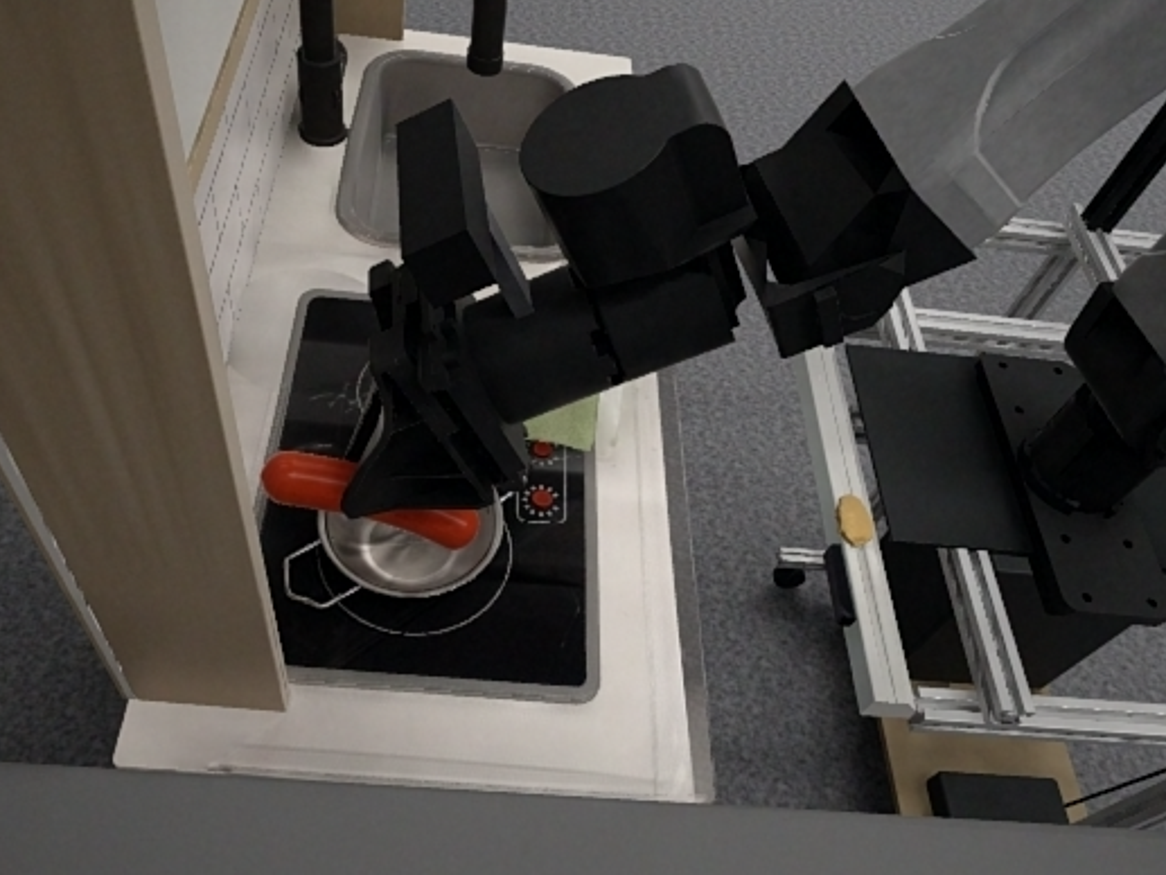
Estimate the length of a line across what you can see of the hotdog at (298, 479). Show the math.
Physical span ~ 3.9 cm
Edge pixels: (261, 473), (344, 487)
Apparent span = sqrt((344 - 261)**2 + (487 - 473)**2) = 84 px
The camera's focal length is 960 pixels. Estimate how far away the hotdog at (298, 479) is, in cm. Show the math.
Distance = focal length * physical span / apparent span = 960 * 3.9 / 84 = 44.6 cm
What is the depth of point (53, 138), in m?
0.207
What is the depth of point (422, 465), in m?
0.444
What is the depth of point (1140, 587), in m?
0.561
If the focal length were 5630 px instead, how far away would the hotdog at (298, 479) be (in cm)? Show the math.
Distance = focal length * physical span / apparent span = 5630 * 3.9 / 84 = 261.4 cm
